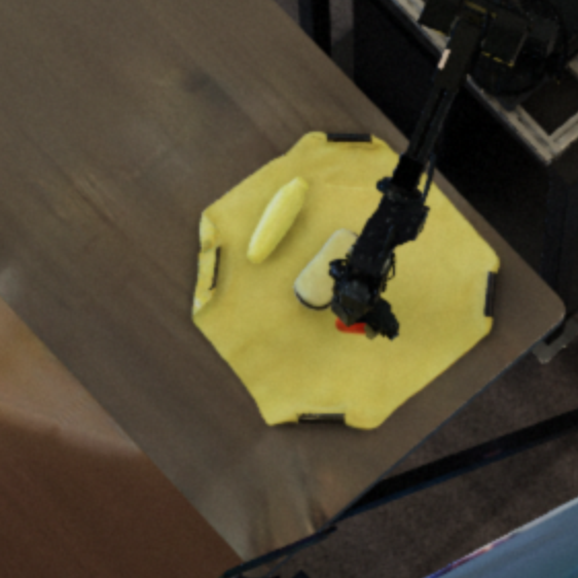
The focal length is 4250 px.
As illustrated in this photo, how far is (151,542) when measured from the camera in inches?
169.80

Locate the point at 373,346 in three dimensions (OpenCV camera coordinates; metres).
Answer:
(0.089, 0.061, 4.479)

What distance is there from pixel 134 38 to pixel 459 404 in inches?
21.23

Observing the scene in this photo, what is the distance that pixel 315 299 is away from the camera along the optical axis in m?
4.46

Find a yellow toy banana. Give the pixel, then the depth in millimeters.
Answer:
[293, 202], 4496 millimeters

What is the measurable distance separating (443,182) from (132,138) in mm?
336

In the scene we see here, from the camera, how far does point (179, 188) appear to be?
178.71 inches

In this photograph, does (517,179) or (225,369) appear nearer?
(225,369)

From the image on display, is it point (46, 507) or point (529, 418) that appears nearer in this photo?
point (46, 507)

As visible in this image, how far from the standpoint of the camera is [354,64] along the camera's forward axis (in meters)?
5.14

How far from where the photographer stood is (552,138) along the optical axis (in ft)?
14.92

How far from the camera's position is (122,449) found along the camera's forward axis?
4.34 meters

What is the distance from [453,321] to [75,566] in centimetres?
49.5

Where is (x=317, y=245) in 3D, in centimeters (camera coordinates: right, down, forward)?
(3.1, -4.6, 451.4)

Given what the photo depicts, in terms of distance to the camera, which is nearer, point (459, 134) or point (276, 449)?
point (276, 449)

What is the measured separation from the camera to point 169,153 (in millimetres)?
4552

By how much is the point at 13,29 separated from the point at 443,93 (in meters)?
0.60

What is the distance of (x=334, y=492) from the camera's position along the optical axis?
4433 mm
